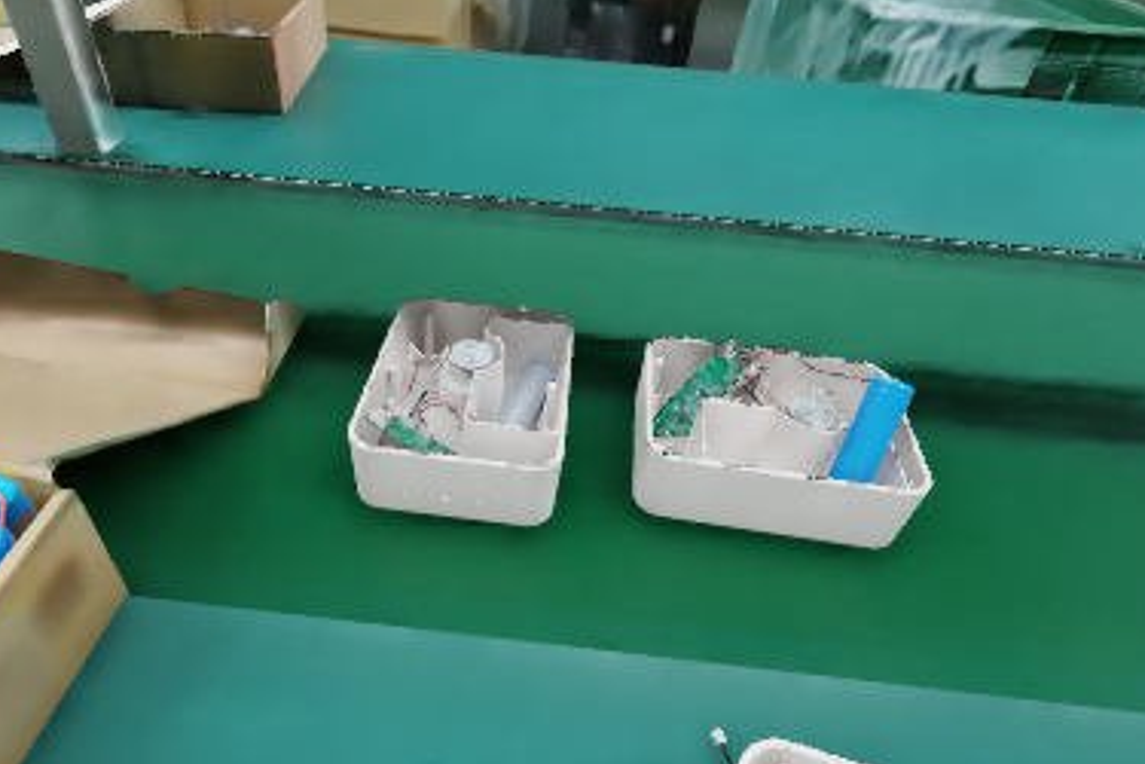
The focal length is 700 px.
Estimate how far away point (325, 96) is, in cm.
73.6
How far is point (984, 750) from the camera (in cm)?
25.7
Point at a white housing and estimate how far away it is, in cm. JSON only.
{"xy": [465, 462], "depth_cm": 30.1}
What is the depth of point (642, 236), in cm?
55.9
